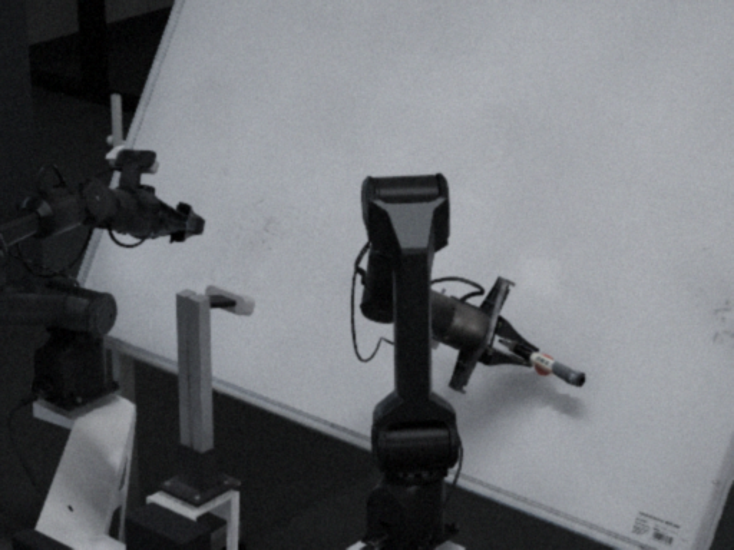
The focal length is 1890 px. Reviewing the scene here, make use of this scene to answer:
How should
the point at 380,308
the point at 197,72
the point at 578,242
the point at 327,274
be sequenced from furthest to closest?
the point at 197,72 → the point at 327,274 → the point at 578,242 → the point at 380,308

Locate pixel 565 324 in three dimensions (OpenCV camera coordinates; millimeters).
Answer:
(267, 67, 2543)

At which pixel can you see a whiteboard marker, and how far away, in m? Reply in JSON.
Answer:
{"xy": [575, 378], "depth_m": 2.454}

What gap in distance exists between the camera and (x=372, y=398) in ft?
8.818

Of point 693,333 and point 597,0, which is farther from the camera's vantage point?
point 597,0

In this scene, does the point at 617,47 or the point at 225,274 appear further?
the point at 225,274

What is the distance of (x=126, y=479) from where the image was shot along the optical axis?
258.4 cm

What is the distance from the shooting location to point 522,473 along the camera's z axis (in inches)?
99.59

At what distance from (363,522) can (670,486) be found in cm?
143.7

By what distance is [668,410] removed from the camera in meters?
2.433

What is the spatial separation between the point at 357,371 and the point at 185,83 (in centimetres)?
60.4

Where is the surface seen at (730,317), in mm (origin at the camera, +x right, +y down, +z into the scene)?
(465, 54, 2415)

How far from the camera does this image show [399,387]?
2.188 meters

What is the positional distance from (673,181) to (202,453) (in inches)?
28.24

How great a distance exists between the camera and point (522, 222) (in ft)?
8.578

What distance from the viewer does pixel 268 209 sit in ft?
9.398

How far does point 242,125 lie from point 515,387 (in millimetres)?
661

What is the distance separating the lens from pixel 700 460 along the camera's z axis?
94.28 inches
